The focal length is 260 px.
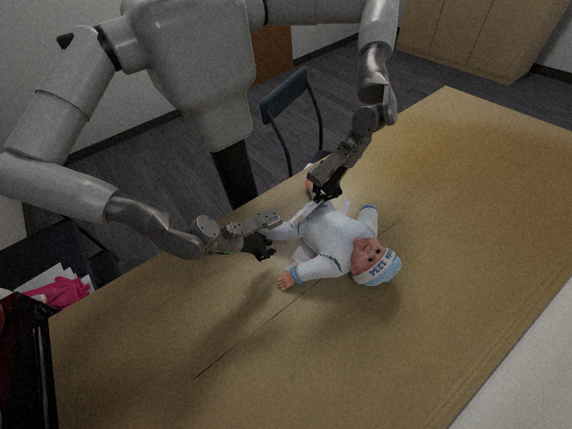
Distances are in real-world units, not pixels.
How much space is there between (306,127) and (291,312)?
2135 mm

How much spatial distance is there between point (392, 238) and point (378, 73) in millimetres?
487

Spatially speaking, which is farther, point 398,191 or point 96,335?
point 398,191

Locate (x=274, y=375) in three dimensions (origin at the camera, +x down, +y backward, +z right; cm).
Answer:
(39.6, -62.9, -2.6)

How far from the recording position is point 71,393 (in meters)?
0.649

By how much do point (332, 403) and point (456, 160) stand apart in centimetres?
97.3

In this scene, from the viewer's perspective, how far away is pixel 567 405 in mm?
318

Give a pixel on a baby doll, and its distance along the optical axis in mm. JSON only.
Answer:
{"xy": [353, 246], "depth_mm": 710}

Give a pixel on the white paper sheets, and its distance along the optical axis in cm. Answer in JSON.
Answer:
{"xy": [51, 275], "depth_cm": 121.8}

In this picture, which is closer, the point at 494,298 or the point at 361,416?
the point at 361,416

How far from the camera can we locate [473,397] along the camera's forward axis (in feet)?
1.856

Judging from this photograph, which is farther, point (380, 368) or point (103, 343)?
point (103, 343)

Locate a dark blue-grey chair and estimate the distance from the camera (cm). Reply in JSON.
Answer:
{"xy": [278, 105], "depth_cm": 127.6}

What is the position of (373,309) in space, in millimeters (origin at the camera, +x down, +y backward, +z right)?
(262, -705, 241)

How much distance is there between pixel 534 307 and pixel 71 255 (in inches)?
71.14

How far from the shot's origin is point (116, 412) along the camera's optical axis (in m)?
0.613

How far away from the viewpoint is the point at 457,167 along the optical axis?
1.009m

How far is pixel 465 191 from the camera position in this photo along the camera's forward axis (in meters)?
0.933

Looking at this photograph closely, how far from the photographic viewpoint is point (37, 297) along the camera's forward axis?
42.16 inches

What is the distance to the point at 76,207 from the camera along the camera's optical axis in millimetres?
486
